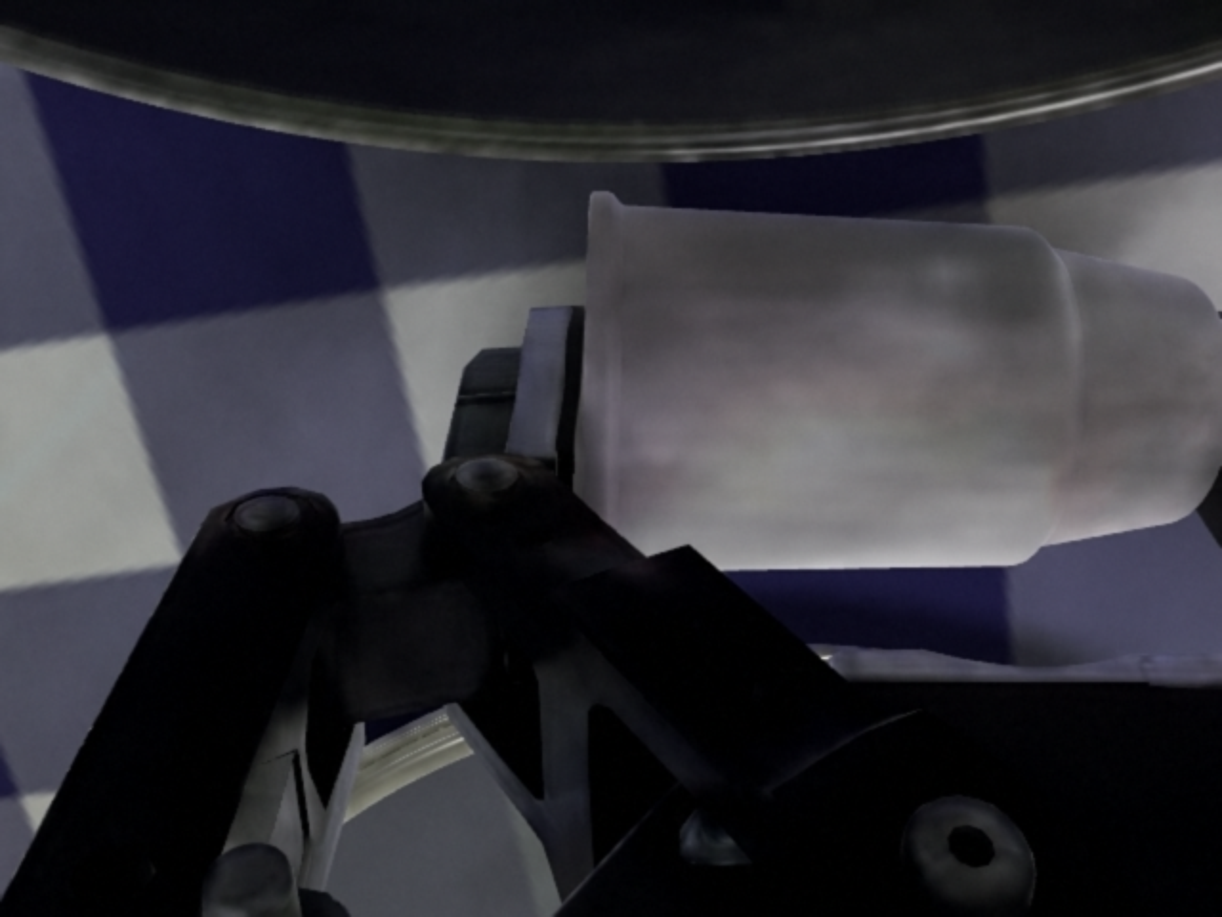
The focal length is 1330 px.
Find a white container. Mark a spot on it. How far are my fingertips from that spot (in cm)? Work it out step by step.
Where the fingertips would meet: at (869, 345), depth ≈ 16.9 cm
White container: at (751, 362), depth ≈ 13.5 cm
Ahead = object depth - fingertip depth = 13.5 - 16.9 = -3.4 cm
Right of the fingertips ≈ -1.8 cm
Down from the fingertips ≈ 0.5 cm
Total distance = sqrt(ahead^2 + right^2 + down^2) = sqrt((-3.4)^2 + (-1.8)^2 + 0.5^2) = 3.9 cm
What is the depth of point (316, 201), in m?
0.19
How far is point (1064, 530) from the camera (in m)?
0.15
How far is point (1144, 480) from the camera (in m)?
0.14
